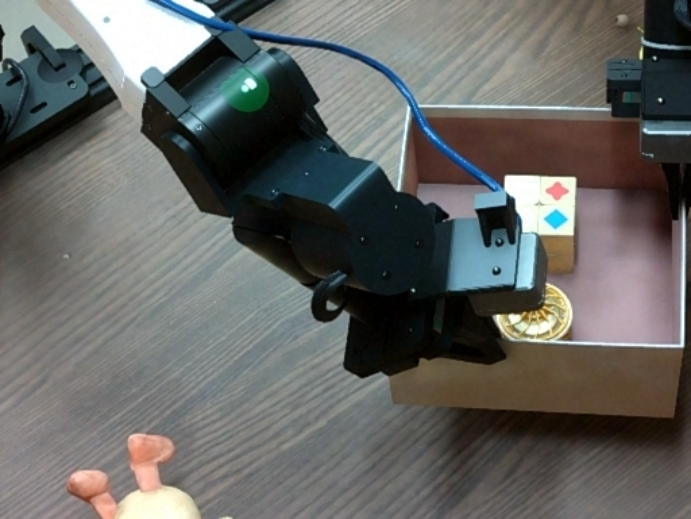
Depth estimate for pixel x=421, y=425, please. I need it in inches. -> 46.4 in.
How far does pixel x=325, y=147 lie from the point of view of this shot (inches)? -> 35.7 in.
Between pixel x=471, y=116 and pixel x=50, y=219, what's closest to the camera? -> Pixel x=471, y=116.
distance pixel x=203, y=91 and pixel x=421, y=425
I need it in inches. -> 14.9 in.
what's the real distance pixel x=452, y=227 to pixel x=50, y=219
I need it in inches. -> 18.3 in.
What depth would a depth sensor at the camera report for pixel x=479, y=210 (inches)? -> 37.1 in.
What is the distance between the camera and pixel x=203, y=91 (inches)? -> 35.2 in.
